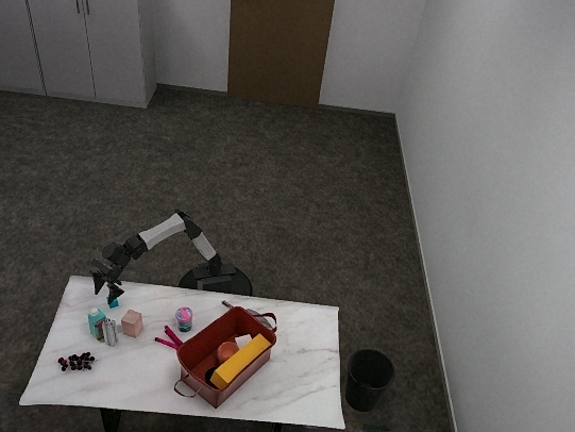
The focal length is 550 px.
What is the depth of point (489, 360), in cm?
263.9
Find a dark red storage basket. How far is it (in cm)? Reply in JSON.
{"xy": [190, 352], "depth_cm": 219.1}
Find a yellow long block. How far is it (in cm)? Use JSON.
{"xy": [252, 351], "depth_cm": 217.9}
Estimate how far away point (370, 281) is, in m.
3.770
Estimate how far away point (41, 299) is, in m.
3.312
